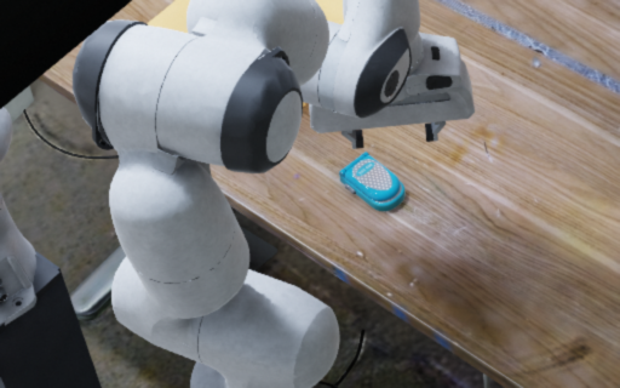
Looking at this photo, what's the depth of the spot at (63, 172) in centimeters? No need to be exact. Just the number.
357

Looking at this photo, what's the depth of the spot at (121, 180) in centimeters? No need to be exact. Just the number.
157

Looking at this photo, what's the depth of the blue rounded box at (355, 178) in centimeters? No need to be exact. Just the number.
233

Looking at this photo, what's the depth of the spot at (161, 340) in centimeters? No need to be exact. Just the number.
180

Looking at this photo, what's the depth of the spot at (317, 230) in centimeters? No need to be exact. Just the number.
231

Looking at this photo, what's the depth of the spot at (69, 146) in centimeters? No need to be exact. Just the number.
362

